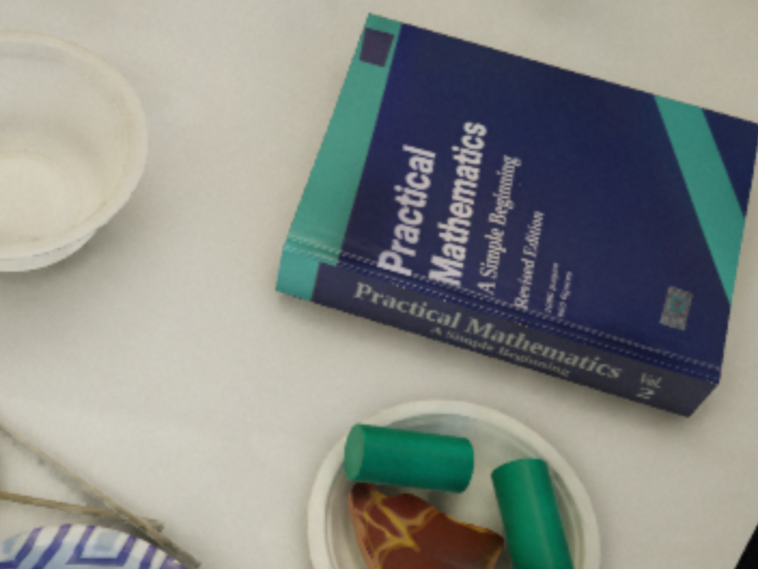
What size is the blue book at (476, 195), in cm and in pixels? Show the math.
Actual span ≈ 23.6 cm
Endpoints: (321, 148), (736, 274)
Span in the image = √((736 − 321)² + (274 − 148)²) = 434 px
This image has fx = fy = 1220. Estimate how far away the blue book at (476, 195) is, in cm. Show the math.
Distance = focal length × actual span / span in the image = 1220 × 23.6 / 434 = 66.3 cm
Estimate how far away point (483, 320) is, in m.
0.653
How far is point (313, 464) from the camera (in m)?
0.646
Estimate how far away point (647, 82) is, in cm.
78.1
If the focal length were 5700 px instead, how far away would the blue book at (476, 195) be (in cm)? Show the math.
Distance = focal length × actual span / span in the image = 5700 × 23.6 / 434 = 310.0 cm
